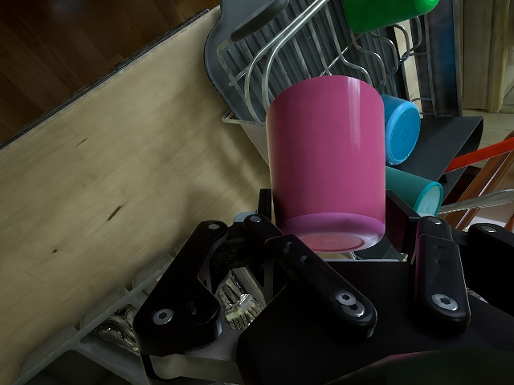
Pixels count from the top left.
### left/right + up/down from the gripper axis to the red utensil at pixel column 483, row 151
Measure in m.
0.272 m to the right; 0.026 m down

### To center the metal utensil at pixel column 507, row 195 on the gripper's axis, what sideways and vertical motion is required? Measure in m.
0.291 m to the right; 0.075 m down

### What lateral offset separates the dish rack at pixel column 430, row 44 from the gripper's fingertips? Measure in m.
0.210 m to the right

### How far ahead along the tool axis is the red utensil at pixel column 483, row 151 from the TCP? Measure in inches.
8.8 in

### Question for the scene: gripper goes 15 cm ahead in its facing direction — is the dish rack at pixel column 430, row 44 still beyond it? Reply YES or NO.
YES

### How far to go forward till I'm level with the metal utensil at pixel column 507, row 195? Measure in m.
0.184 m

